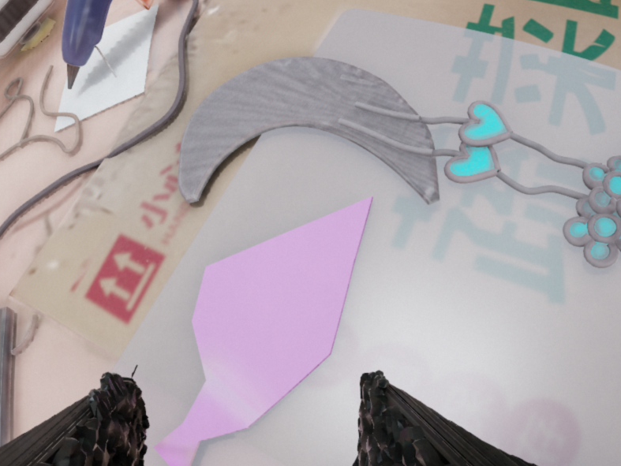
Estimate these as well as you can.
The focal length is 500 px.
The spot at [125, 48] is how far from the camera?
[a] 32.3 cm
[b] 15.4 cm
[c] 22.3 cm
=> a
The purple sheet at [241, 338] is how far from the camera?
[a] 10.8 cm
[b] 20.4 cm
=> b
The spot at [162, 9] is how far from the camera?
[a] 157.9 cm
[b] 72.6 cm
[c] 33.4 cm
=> c
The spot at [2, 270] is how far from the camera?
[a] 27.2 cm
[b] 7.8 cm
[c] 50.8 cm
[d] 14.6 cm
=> a
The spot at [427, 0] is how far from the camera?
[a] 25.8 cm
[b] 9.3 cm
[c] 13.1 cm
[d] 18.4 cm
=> a
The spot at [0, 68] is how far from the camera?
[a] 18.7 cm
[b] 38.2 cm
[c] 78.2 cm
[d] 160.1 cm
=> b
